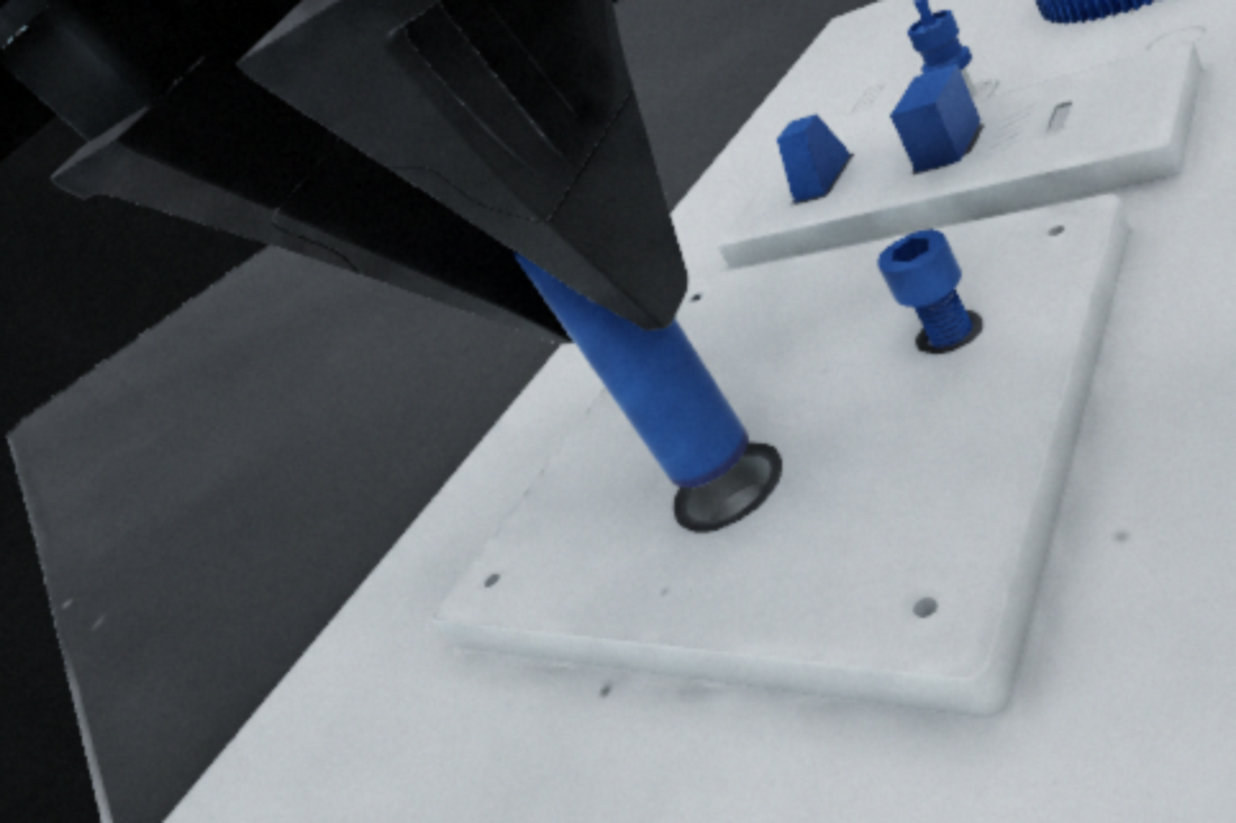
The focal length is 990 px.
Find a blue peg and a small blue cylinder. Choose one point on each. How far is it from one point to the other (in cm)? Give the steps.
Blue peg: pixel (647, 367), depth ≈ 15.7 cm
Small blue cylinder: pixel (916, 265), depth ≈ 16.9 cm
Gap across the image ≈ 4.9 cm
Depth gap = 16.9 - 15.7 = 1.2 cm
Straight-line distance = √(gap across the image² + depth gap²) = √(4.9² + 1.2²) = 5.0 cm
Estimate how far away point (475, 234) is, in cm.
15.4
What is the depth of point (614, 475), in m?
0.198
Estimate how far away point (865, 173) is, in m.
0.262
